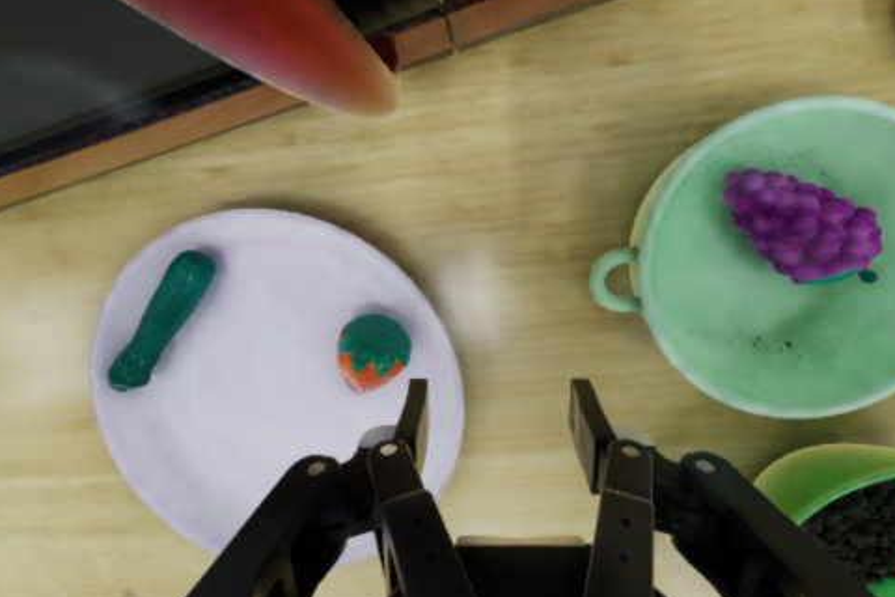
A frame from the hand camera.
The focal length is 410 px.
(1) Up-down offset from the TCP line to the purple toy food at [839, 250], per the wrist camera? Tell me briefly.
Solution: Target offset 51 mm up.
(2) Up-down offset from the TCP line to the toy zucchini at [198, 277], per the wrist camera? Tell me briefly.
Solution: Target offset 23 mm up.
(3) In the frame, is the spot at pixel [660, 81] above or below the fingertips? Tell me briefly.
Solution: The spot at pixel [660, 81] appears above the fingertips in the frame.
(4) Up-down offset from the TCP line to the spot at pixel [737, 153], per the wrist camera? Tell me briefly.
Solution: Target offset 97 mm up.
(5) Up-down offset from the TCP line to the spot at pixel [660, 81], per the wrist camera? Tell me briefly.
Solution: Target offset 138 mm up.
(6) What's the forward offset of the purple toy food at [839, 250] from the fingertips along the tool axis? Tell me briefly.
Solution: About 45 mm.
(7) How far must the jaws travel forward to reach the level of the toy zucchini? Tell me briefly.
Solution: About 91 mm, forward only.
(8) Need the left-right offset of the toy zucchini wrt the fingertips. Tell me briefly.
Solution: I'd say 178 mm to the left.
